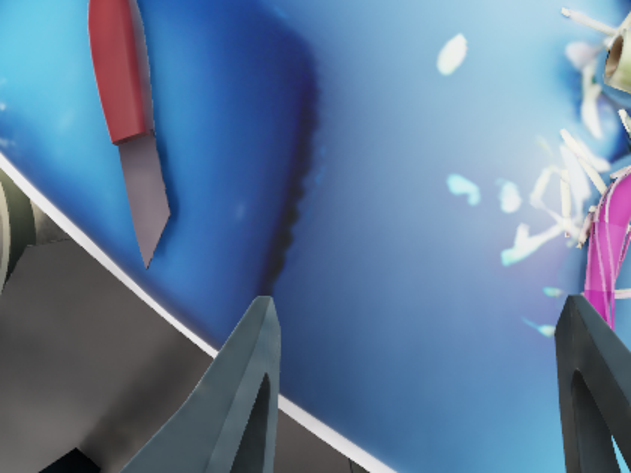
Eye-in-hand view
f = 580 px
(1) Tell me the distance between the camera and the surface at <98, 212>. Roughly is fine. Tell me briefly.
Solution: I'd estimate 23 cm.
(2) How far off is the surface at <209, 322> from the surface at <120, 244>? Roughly is fine. Tell me briefly.
Solution: About 5 cm apart.
(3) Work out how far the surface at <209, 322> is from the camera's viewpoint. Roughly is fine. Tell me briefly.
Solution: Roughly 23 cm.
(4) what's the real distance the surface at <57, 425> to the surface at <619, 320>
Roughly is fine. Tell me briefly.
Solution: About 82 cm, straight-line.
(5) What's the distance between the surface at <98, 212> and the surface at <448, 418>? Roughly is fine. Tell me briefly.
Solution: ~16 cm
(6) Work out how far the surface at <57, 425> is from the camera's viewpoint. Roughly is fine. Tell me briefly.
Solution: The camera is 80 cm from the surface at <57, 425>.
(7) Please tell me the depth of the surface at <448, 418> as seen from the camera. Roughly is fine. Tell me briefly.
Solution: About 22 cm.
(8) The surface at <619, 320> is how far from the camera? Roughly is fine. Tell me briefly.
Solution: Approximately 21 cm.
